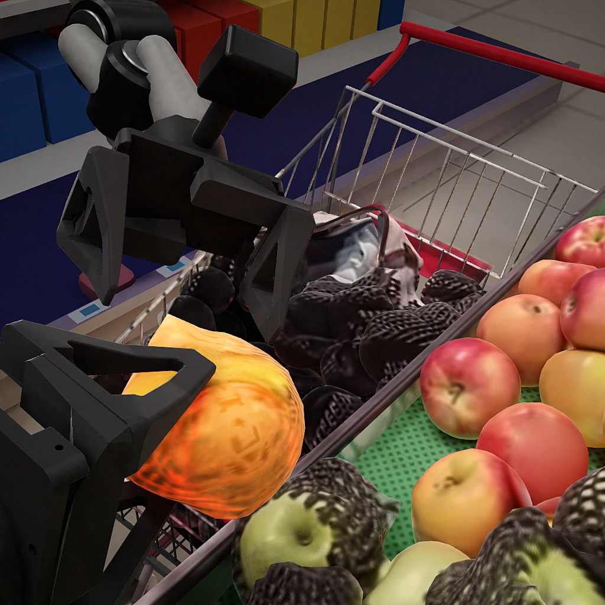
| direct distance the red apple near (455,384)–the point at (565,370) | 81 millimetres. |
| distance camera to the shopping cart near (449,257) | 1213 millimetres. |
| the red apple near (455,384) depth (from camera) | 557 millimetres. |
| lens-to-point at (91,554) distance | 246 millimetres. |
| camera depth of the point at (565,370) | 552 millimetres. |
| depth reading for the point at (578,406) | 541 millimetres. |
| the point at (197,168) camera depth | 435 millimetres. |
| distance to the point at (518,548) minus distance to the point at (8,362) | 75 millimetres. |
